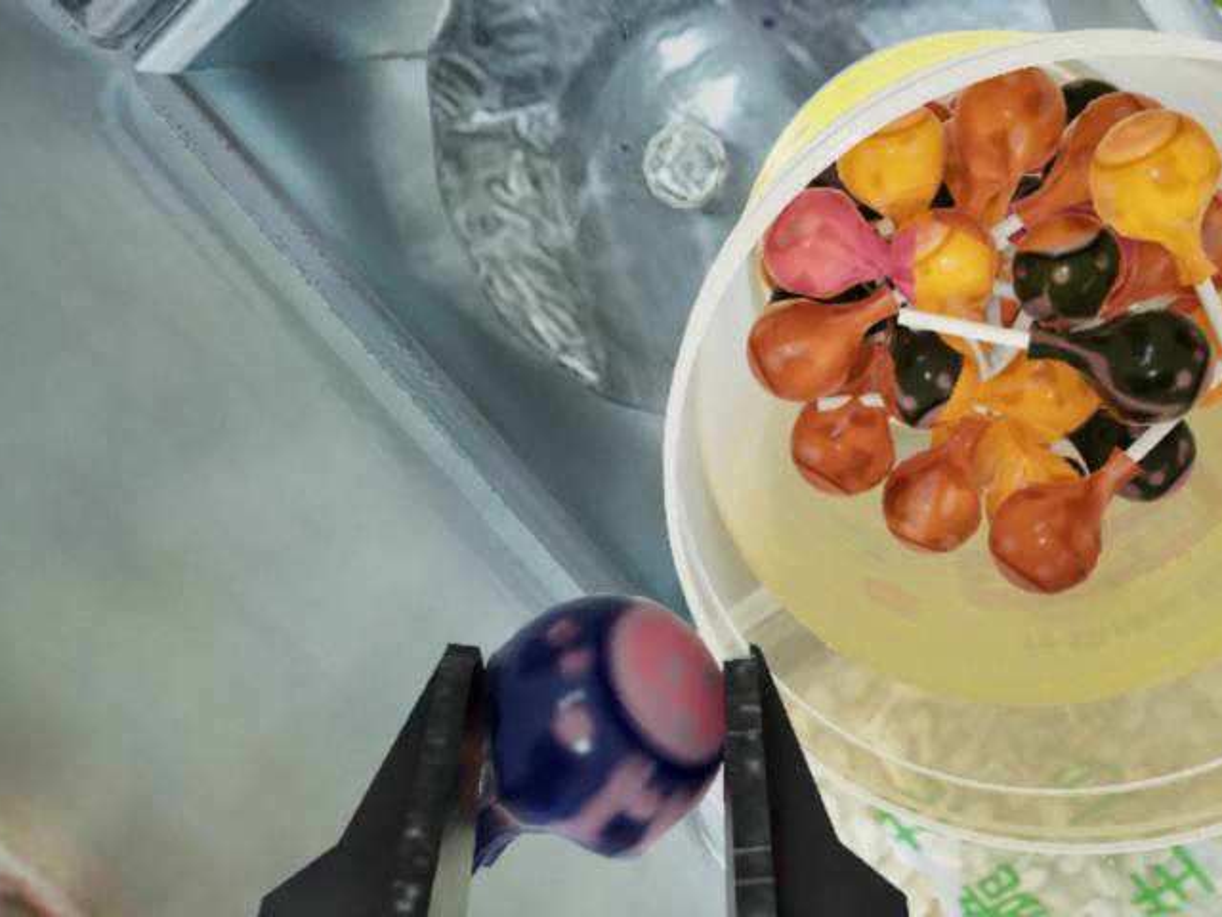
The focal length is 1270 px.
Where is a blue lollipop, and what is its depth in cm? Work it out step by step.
Pixel: (596, 749)
Endpoints: (595, 853), (610, 592)
Size in pixels = sqrt((610 - 595)^2 + (853 - 592)^2) = 261 px
True size ≈ 2.5 cm
Distance = focal length * true size / size in pixels = 1270 * 2.5 / 261 = 12.2 cm
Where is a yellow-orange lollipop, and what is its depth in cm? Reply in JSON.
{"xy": [1158, 191], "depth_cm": 25.4}
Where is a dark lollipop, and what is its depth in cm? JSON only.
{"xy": [1121, 354], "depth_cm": 27.1}
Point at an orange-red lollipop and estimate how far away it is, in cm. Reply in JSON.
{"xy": [1058, 537], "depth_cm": 28.0}
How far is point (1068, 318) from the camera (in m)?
0.297
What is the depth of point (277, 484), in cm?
37.7
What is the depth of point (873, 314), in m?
0.306
